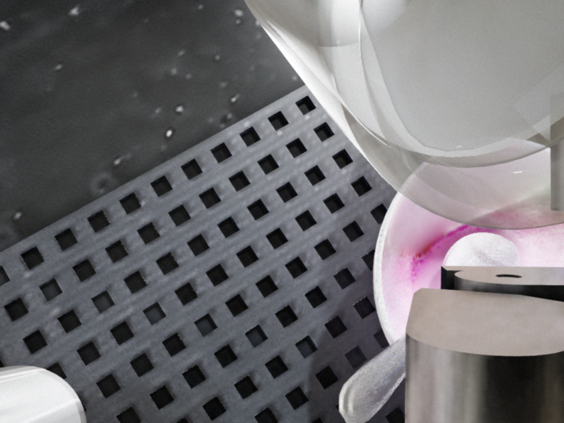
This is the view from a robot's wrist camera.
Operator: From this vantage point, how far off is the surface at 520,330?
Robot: About 5.0 centimeters from the camera.
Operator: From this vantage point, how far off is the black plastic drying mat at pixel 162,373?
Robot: About 29.3 centimeters from the camera.
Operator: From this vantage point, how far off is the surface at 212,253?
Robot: About 30.9 centimeters from the camera.
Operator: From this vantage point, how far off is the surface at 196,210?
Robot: About 31.2 centimeters from the camera.
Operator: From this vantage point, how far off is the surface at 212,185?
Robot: About 31.6 centimeters from the camera.
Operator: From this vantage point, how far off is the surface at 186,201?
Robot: About 31.3 centimeters from the camera.
